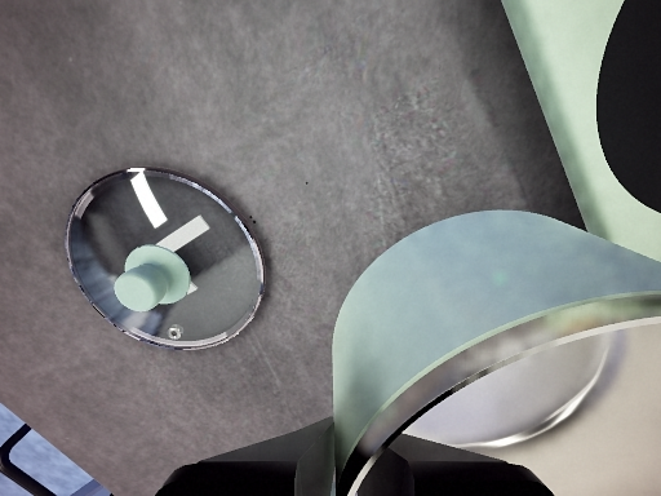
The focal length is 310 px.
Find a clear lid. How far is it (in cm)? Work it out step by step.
Location: (147, 239)
Opposite edges: (91, 183), (239, 331)
Apparent size = sqrt((239 - 91)^2 + (331 - 183)^2) = 209 px
Actual size ≈ 15.6 cm
Depth = focal length * actual size / apparent size = 310 * 15.6 / 209 = 23.1 cm
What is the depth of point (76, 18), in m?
0.20
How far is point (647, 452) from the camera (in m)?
0.15
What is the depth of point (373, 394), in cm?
9.4
